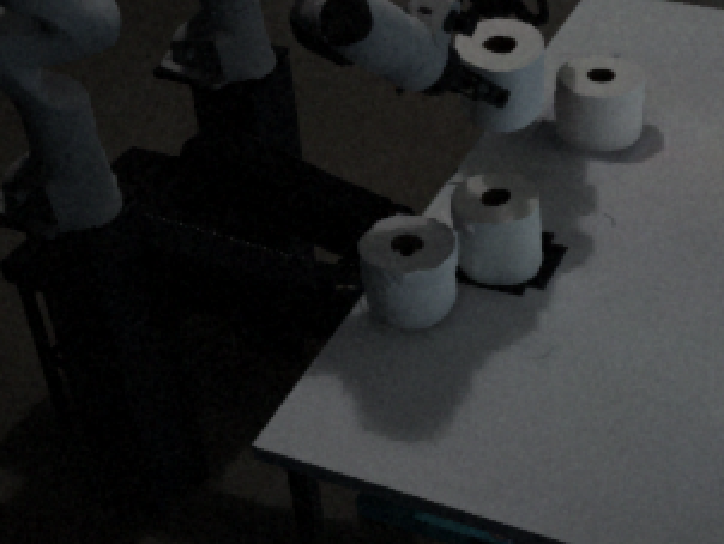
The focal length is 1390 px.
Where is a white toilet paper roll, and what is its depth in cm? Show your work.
Location: (583, 113)
Endpoints: (599, 55), (599, 150)
Apparent size = 150 − 55 = 95 px
Physical size ≈ 15.7 cm
Distance = focal length × physical size ÷ apparent size = 1390 × 15.7 ÷ 95 = 229.7 cm
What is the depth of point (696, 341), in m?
1.832
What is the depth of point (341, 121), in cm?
371.4
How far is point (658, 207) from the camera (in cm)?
206.8
